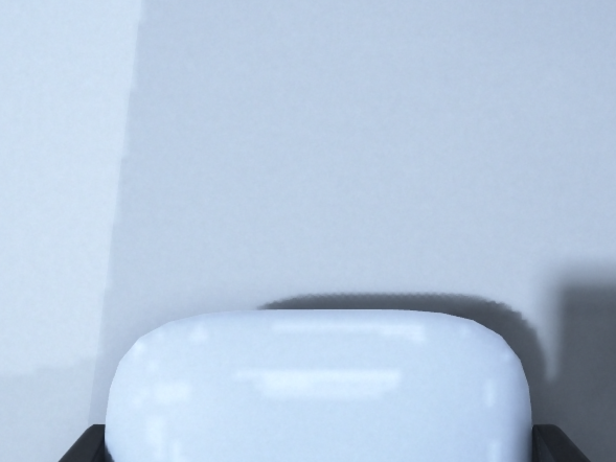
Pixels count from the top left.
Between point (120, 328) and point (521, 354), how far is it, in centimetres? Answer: 7.5 centimetres
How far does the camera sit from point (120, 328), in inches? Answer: The depth is 5.6 inches.
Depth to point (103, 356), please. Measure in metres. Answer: Estimated at 0.142 metres.
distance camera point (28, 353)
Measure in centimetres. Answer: Close to 14.7 centimetres.
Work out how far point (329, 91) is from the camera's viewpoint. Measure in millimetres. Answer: About 144 millimetres from the camera.
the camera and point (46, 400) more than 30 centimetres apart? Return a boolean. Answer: False
